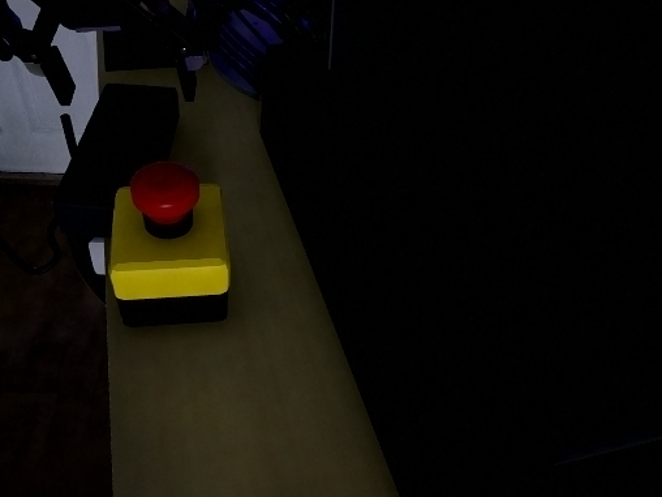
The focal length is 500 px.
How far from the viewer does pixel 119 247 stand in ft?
0.873

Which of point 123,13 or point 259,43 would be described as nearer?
point 123,13

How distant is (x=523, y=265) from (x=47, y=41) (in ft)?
0.988

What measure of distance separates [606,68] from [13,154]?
1.922 m

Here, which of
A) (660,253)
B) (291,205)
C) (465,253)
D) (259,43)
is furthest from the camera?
(259,43)

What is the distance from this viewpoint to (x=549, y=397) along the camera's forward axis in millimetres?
198

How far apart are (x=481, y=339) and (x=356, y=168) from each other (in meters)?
0.129

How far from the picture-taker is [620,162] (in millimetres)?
313

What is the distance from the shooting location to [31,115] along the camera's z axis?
5.340 ft

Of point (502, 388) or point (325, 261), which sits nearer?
point (502, 388)

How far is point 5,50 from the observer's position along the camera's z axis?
11.70 inches

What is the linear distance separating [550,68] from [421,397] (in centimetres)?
27.1

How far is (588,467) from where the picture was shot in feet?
0.663

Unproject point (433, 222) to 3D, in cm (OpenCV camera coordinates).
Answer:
(4.6, -1.2, 25.4)

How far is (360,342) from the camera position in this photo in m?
0.284

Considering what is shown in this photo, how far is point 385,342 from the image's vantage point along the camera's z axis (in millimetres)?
253

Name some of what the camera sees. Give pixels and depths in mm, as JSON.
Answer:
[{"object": "emergency stop button", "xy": [153, 265], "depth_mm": 263}]

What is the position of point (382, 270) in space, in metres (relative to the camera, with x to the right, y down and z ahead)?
(0.022, 0.011, 0.252)
